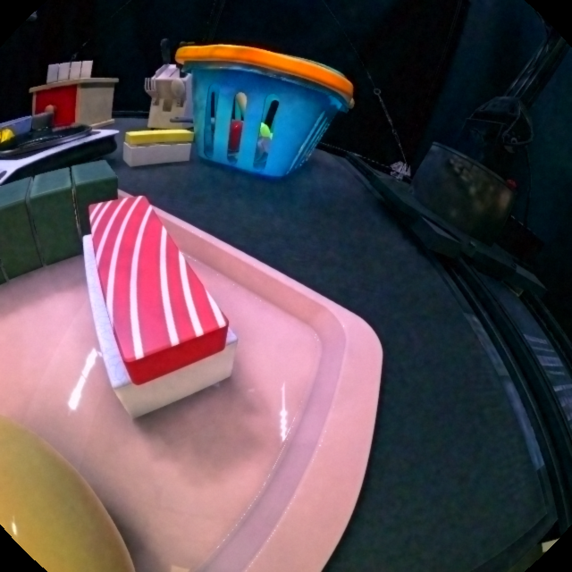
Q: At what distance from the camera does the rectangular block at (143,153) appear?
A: Seen from the camera, the rectangular block at (143,153) lies at a depth of 20.8 centimeters.
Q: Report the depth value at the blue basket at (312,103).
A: The blue basket at (312,103) is at a depth of 19.3 centimeters.
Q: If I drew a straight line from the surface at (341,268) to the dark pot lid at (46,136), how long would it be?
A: The direct distance between the surface at (341,268) and the dark pot lid at (46,136) works out to 27.8 centimeters.
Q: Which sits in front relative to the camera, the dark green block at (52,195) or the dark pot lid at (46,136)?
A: Between the dark green block at (52,195) and the dark pot lid at (46,136), the one closer to the camera is the dark green block.
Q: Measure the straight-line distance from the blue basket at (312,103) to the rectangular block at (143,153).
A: The 3D distance between the blue basket at (312,103) and the rectangular block at (143,153) comes to 17.2 centimeters.
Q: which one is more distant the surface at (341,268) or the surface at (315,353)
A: Comparing the surface at (315,353) and the surface at (341,268), the more distant object is the surface at (341,268).
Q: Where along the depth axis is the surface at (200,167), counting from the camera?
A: The surface at (200,167) lies at roughly 24.6 centimeters from the camera.
